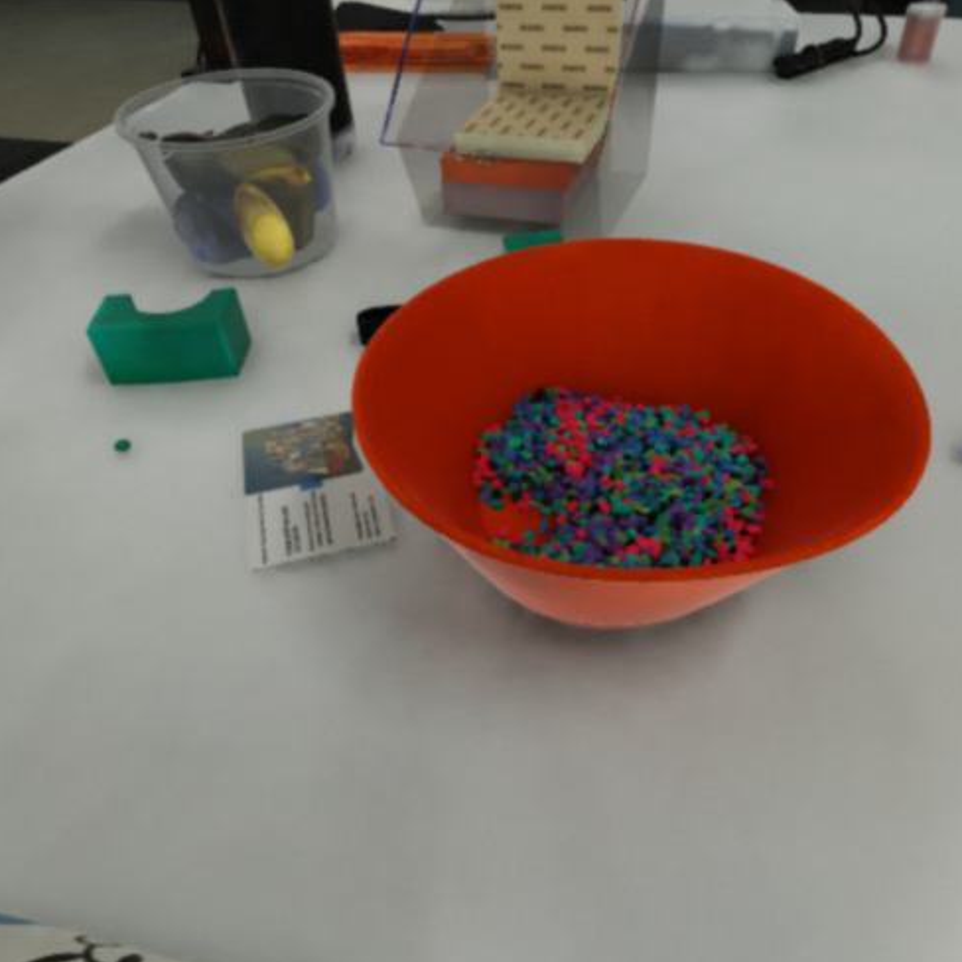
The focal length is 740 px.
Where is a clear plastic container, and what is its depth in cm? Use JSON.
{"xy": [531, 113], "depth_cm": 38.1}
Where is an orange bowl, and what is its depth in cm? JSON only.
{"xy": [708, 322], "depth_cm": 29.5}
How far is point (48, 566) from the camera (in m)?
0.274
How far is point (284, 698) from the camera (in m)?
0.233
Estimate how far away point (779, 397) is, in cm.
27.7
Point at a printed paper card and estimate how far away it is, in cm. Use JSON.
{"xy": [284, 487], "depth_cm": 29.7}
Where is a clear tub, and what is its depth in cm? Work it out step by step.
Pixel: (217, 192)
Edges: (150, 174), (333, 171)
Span in the image = √((333 - 150)² + (174 - 171)²) = 183 px
Real span ≈ 9.3 cm
Depth = focal length × real span / span in the image = 740 × 9.3 / 183 = 37.6 cm
